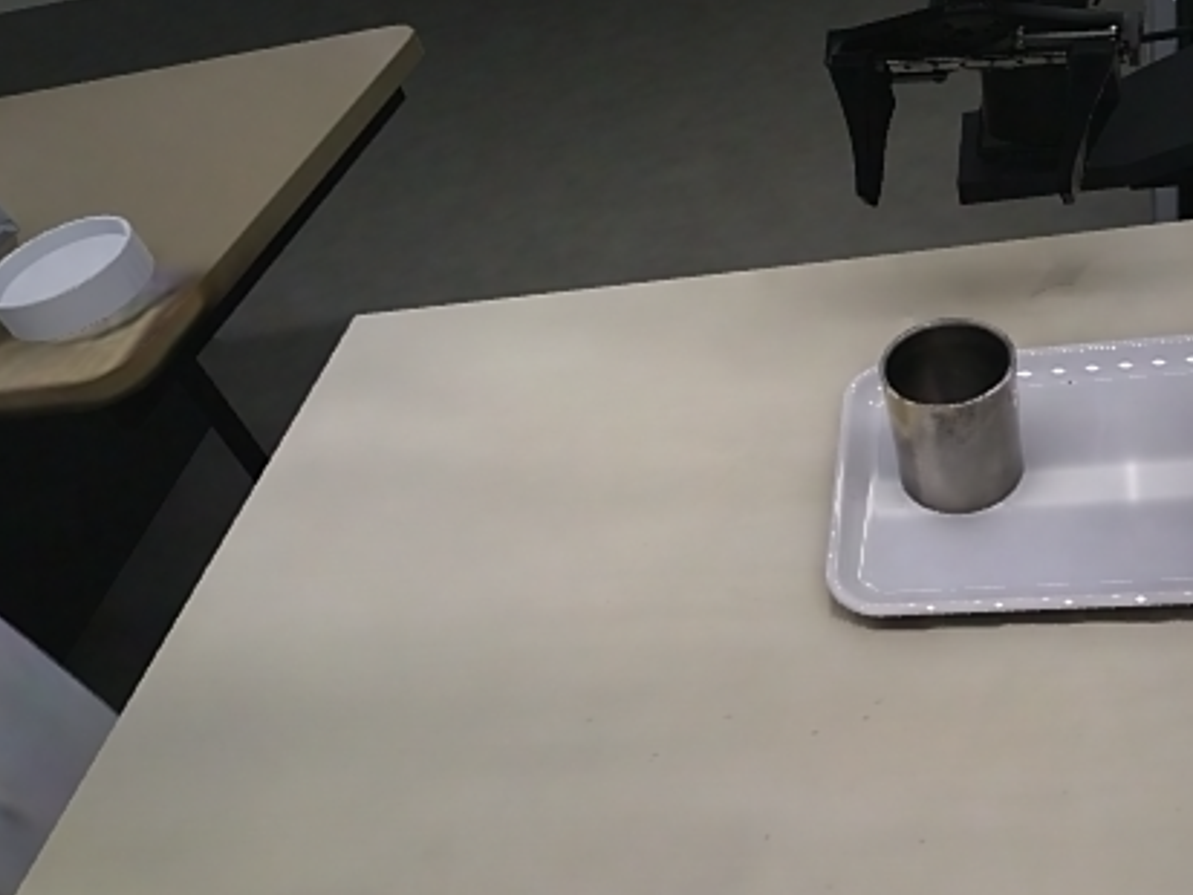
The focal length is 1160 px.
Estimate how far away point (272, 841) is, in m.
0.580
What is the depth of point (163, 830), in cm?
59.9
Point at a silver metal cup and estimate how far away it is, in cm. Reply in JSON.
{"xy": [966, 379], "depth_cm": 64.6}
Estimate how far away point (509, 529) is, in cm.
70.1
